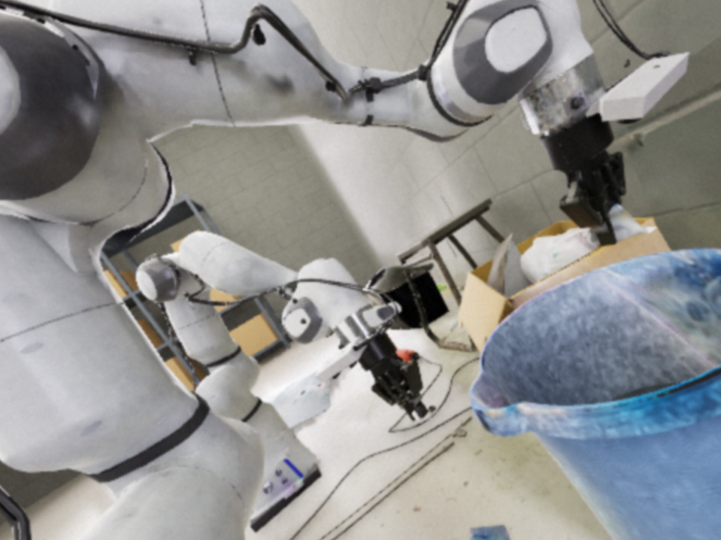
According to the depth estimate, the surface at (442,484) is 615 millimeters from the camera.
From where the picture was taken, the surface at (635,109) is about 294 millimeters away.
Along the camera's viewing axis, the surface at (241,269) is 749 millimeters out.
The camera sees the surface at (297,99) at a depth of 320 millimeters.
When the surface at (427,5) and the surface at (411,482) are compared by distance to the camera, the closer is the surface at (411,482).
